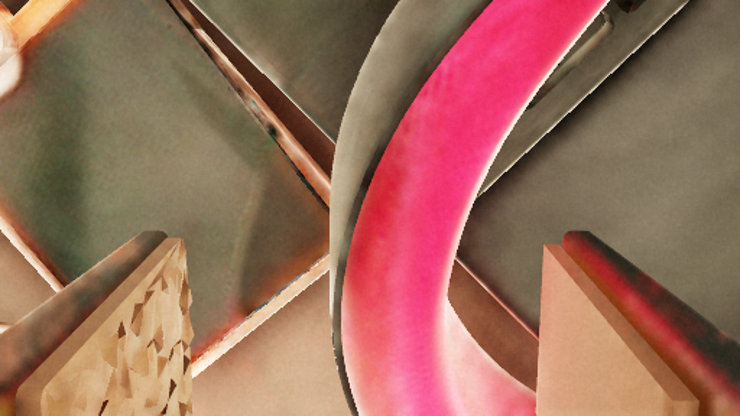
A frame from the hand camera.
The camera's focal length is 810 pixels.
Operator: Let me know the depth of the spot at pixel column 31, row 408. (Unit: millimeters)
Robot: The spot at pixel column 31, row 408 sits about 60mm away.
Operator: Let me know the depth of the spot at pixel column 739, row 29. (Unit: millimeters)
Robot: The spot at pixel column 739, row 29 sits about 144mm away.
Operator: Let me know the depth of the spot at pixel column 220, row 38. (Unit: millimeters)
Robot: The spot at pixel column 220, row 38 sits about 174mm away.
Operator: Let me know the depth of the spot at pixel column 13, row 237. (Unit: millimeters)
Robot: The spot at pixel column 13, row 237 sits about 172mm away.
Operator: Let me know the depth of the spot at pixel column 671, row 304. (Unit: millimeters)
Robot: The spot at pixel column 671, row 304 sits about 77mm away.
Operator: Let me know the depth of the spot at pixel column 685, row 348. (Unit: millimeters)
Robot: The spot at pixel column 685, row 348 sits about 67mm away.
